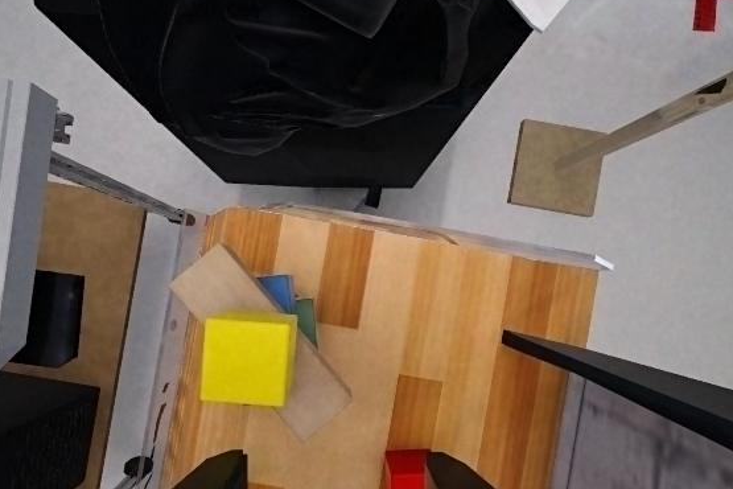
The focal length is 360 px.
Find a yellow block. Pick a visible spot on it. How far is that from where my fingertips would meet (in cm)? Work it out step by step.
Where the fingertips would meet: pixel (335, 486), depth ≈ 10.7 cm
Yellow block: pixel (259, 350), depth ≈ 12.4 cm
Ahead = object depth − fingertip depth = 12.4 − 10.7 = 1.7 cm
Right of the fingertips ≈ -2.6 cm
Down from the fingertips ≈ -3.8 cm
Straight-line distance = √(ahead² + right² + down²) = √(1.7² + (-2.6)² + (-3.8)²) = 4.9 cm
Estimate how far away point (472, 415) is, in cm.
22.8
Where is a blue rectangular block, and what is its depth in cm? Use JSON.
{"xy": [284, 291], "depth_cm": 16.8}
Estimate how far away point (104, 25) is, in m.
0.216
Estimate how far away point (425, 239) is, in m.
0.228
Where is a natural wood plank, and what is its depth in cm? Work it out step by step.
Position in the image: (226, 286)
Edges: (199, 322), (254, 276)
Span in the image = √((254 − 199)² + (322 − 276)²) = 72 px
Real span ≈ 3.1 cm
Depth = focal length × real span / span in the image = 360 × 3.1 / 72 = 15.5 cm
